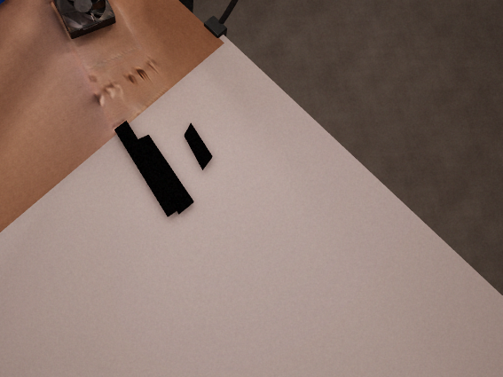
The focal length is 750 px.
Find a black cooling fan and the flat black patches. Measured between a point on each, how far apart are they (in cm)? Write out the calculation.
Black cooling fan: at (83, 24), depth ≈ 139.6 cm
Flat black patches: at (145, 159), depth ≈ 133.8 cm
Difference in the image plane ≈ 28.4 cm
Depth difference = 139.6 − 133.8 = 5.8 cm
Total distance = √(difference in the image plane² + depth difference²) = √(28.4² + 5.8²) = 29.0 cm
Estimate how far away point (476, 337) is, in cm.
128.4
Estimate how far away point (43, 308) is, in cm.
125.7
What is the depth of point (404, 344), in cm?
127.3
